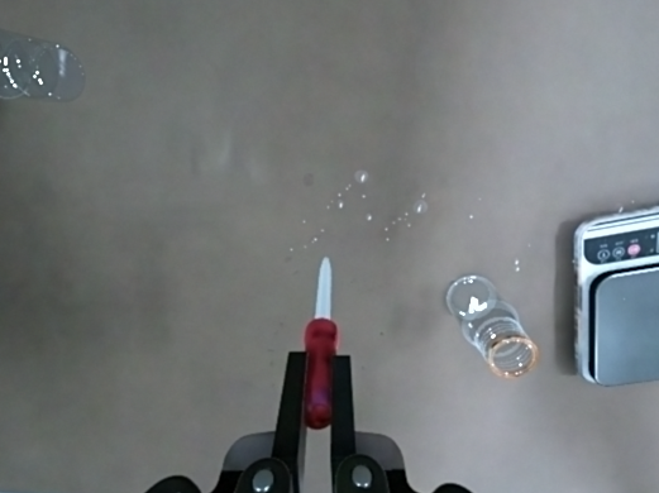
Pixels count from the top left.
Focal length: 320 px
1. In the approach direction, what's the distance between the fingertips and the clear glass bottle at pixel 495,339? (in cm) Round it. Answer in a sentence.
In the gripper's forward direction, the gap from the tips to the clear glass bottle at pixel 495,339 measures 14 cm.
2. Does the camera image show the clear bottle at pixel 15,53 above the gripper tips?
Yes.
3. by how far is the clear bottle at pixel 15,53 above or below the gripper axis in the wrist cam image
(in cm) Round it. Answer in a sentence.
In the gripper's frame, the clear bottle at pixel 15,53 sits relative to its pointing line, up or down, at 14 cm up.
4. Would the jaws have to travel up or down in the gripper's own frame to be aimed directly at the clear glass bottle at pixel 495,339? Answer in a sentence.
For pointing at the clear glass bottle at pixel 495,339, the required vertical shift in gripper coordinates is down.
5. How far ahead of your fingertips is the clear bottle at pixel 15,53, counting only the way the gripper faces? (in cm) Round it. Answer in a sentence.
To be level with the clear bottle at pixel 15,53, the gripper must still advance 18 cm.
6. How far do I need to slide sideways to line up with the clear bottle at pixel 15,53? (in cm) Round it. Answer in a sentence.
The TCP must translate sideways to align with the clear bottle at pixel 15,53, by 25 cm left.
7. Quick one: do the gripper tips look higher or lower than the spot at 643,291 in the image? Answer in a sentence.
The gripper tips are lower in the image.
